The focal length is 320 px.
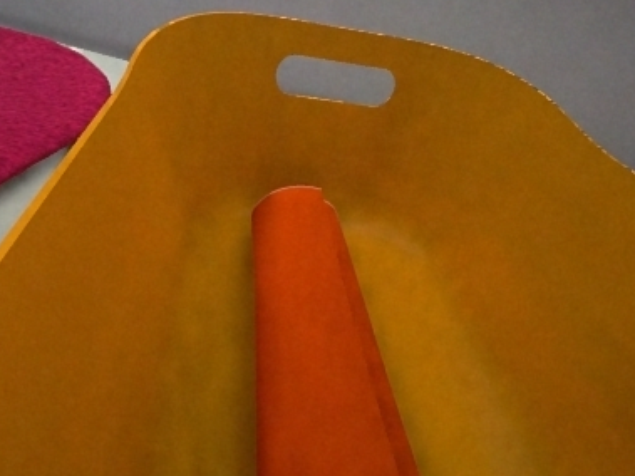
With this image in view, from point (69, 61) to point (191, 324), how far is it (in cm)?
36.8

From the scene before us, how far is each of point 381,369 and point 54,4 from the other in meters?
0.606

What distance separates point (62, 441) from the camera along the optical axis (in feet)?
0.199

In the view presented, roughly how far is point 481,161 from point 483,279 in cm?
7.4

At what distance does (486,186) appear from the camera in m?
0.225

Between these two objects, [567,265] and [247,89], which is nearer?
[567,265]

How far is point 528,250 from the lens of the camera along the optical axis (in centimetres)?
19.3

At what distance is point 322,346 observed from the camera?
0.132m

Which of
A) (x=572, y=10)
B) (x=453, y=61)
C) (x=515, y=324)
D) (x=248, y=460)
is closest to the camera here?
(x=248, y=460)

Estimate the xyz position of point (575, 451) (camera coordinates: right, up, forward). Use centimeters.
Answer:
(10.7, -9.4, 15.1)

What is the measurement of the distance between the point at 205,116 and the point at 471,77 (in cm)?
16.2

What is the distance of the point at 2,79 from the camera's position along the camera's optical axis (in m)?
0.287

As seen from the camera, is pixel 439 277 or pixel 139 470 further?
pixel 439 277

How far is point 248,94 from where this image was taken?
20.6 centimetres

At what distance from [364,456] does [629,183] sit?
0.520 ft

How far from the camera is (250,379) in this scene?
6.14 inches

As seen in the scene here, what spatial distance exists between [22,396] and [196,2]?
0.480 m

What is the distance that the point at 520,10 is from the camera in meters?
0.384

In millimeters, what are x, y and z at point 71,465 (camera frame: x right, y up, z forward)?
(-60, -55, 63)

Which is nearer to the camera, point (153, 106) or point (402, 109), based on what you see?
point (153, 106)

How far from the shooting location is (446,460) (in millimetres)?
156

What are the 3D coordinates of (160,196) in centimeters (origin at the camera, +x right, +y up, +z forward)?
(-8.0, 1.9, 14.8)

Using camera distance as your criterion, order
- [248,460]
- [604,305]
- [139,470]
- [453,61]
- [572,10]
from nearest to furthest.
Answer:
[139,470], [248,460], [604,305], [453,61], [572,10]
